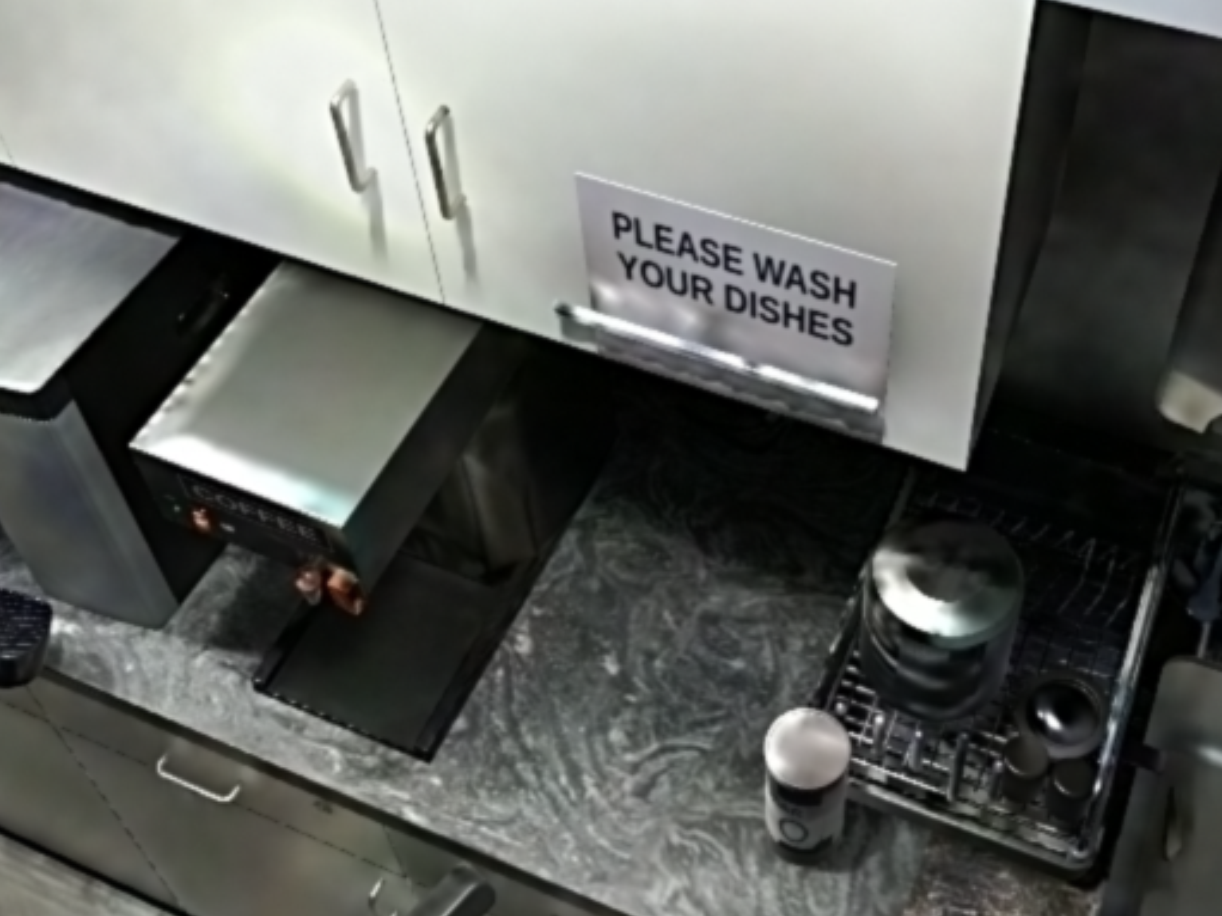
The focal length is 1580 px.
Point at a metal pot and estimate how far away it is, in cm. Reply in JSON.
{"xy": [929, 620], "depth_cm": 145.9}
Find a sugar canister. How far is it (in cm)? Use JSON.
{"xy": [816, 764], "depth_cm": 141.7}
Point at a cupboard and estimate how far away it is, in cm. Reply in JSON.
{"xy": [53, 795], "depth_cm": 212.6}
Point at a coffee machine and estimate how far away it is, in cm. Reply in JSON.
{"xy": [264, 436], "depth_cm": 134.5}
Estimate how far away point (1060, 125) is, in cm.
131.6
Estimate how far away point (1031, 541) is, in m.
1.761
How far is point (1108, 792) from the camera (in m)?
1.534
